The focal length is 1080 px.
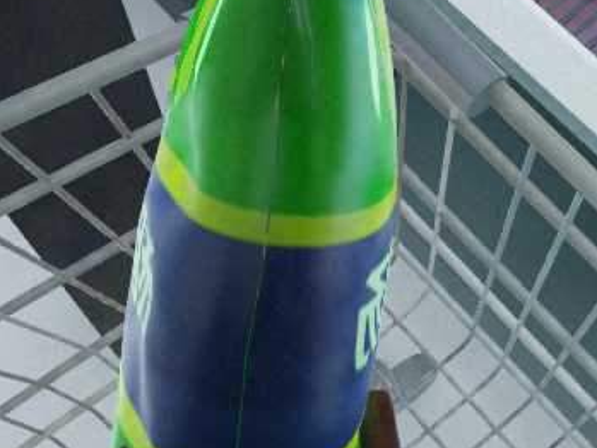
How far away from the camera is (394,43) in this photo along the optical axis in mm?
365

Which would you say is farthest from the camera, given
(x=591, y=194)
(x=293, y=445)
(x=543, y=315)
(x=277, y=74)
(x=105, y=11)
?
(x=105, y=11)

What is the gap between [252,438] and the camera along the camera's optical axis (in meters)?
0.149

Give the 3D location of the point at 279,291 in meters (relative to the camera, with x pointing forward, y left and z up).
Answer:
(0.141, 0.002, -0.009)

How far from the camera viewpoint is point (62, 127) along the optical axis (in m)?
0.604

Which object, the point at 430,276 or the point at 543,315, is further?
the point at 430,276

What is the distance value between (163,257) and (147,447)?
0.101 ft

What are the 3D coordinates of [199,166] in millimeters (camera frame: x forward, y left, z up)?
(144, 13, 8)

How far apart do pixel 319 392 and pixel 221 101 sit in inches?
1.74

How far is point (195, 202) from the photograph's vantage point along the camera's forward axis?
14.4 centimetres

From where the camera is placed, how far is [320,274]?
0.143 meters

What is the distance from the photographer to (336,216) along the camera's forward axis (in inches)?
5.55

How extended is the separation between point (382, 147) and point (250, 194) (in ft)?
0.074

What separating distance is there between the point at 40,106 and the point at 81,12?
0.218m

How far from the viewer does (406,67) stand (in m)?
0.395

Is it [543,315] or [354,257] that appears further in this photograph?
[543,315]

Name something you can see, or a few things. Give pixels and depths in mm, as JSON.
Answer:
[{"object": "gray shopping cart", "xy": [440, 48], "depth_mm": 352}, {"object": "green sausage bag", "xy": [281, 159], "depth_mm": 134}]

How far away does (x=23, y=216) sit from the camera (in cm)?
65.3
